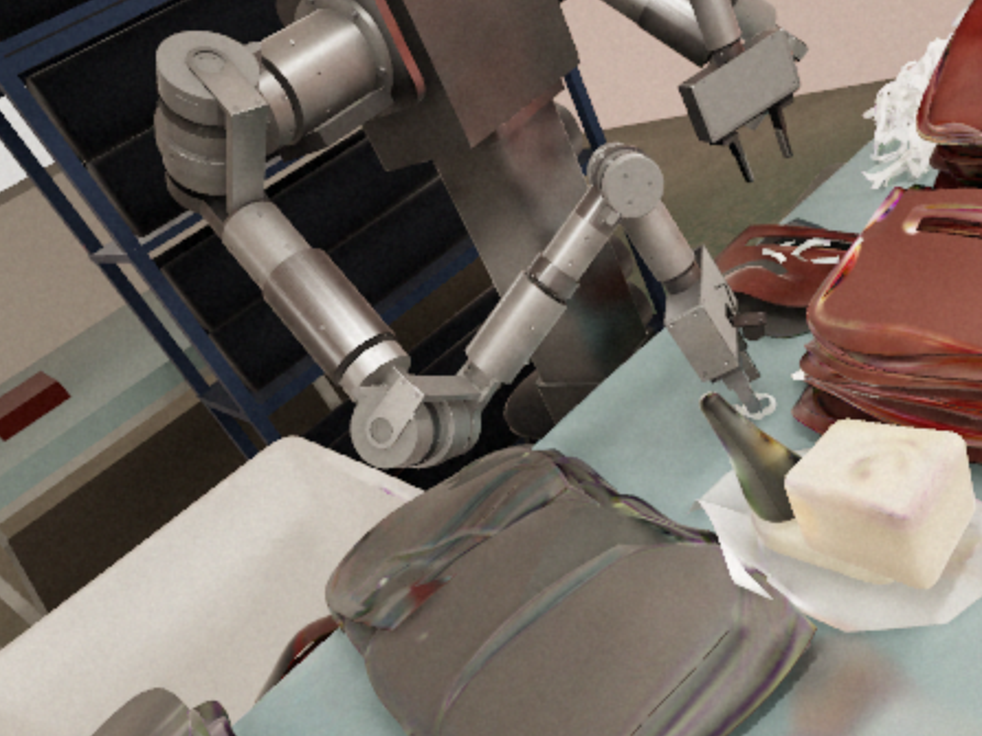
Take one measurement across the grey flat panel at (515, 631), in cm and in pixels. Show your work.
Physical span ≈ 22.0 cm
Edge pixels: (454, 682), (621, 545)
Span in pixels = sqrt((621 - 454)^2 + (682 - 545)^2) = 216 px
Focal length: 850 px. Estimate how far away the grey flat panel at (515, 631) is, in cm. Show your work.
Depth = focal length * physical span / span in pixels = 850 * 22.0 / 216 = 86.6 cm
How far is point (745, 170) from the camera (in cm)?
123.4
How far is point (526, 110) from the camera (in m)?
1.119
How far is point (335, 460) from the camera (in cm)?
153.2
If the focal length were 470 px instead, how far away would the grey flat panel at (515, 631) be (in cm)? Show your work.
Depth = focal length * physical span / span in pixels = 470 * 22.0 / 216 = 47.9 cm
